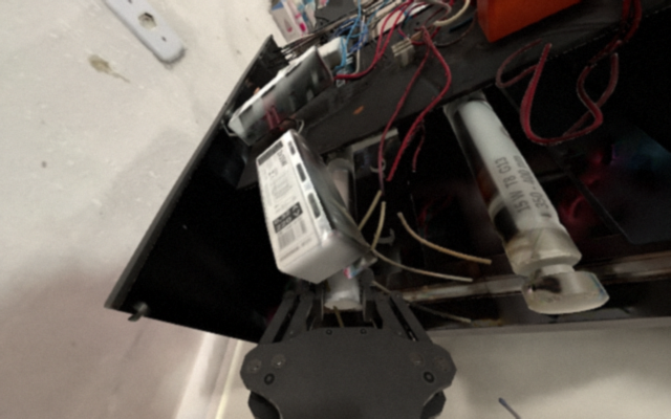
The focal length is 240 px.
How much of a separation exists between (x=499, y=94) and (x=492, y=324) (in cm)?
25.4

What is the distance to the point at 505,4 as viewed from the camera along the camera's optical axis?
5.91 inches

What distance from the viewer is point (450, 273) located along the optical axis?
190 millimetres

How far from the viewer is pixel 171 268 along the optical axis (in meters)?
0.172

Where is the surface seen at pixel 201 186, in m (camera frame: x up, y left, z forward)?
(0.020, 0.119, 0.213)

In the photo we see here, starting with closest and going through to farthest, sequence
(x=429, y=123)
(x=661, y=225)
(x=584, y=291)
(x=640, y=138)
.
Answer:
(x=584, y=291) → (x=661, y=225) → (x=640, y=138) → (x=429, y=123)

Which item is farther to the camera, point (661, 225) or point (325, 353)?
point (661, 225)

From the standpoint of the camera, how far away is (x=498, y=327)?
0.157 meters

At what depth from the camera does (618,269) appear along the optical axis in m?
0.143

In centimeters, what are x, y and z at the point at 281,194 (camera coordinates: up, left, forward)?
(0.9, 3.2, 14.1)

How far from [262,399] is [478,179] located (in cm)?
15.9

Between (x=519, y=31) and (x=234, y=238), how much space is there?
27.8 centimetres

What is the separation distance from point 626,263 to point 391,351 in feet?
0.514

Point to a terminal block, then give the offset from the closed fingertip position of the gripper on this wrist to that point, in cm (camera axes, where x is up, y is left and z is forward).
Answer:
[402, 52], offset (18.1, -5.3, 3.5)

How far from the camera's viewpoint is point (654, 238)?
14.3 centimetres

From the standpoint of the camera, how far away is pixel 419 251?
326 millimetres

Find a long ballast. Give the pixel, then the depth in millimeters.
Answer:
(293,214), 126 millimeters

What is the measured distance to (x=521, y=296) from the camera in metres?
0.159

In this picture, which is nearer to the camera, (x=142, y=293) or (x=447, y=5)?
(x=142, y=293)
